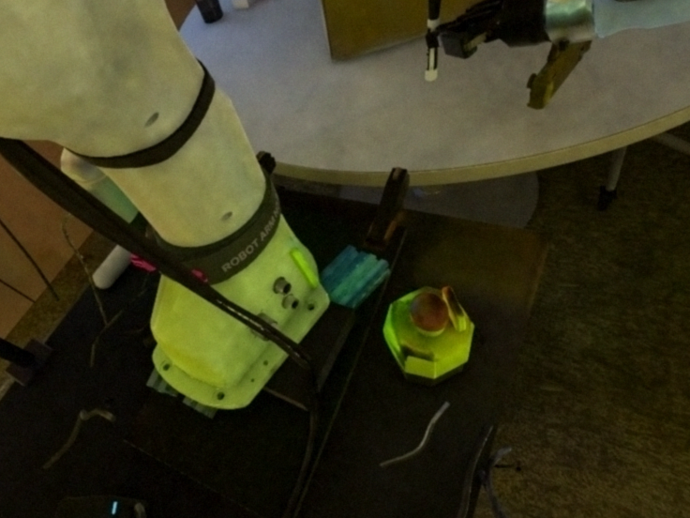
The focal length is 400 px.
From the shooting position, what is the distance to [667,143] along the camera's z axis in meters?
1.43

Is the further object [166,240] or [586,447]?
[586,447]

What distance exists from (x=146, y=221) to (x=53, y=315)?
1.51 m

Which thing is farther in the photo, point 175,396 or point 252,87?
point 252,87

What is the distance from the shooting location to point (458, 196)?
154.3cm

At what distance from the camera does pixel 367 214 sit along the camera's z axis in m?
0.59

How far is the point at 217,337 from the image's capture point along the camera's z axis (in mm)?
351

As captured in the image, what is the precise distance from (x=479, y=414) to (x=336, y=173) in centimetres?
43.5

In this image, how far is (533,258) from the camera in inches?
19.72

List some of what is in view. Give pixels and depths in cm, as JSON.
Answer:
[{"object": "stop button", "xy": [440, 325], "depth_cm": 36.7}]

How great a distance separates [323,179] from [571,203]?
1.10 m

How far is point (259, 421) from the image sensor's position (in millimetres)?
414

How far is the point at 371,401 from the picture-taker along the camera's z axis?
42.4 cm

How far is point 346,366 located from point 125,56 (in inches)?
13.83

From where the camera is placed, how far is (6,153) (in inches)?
7.98

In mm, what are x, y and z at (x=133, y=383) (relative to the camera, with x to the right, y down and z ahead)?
(-279, 165, 480)

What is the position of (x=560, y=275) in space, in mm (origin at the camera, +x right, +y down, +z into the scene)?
(650, 62, 1309)

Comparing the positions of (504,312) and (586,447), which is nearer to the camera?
(504,312)
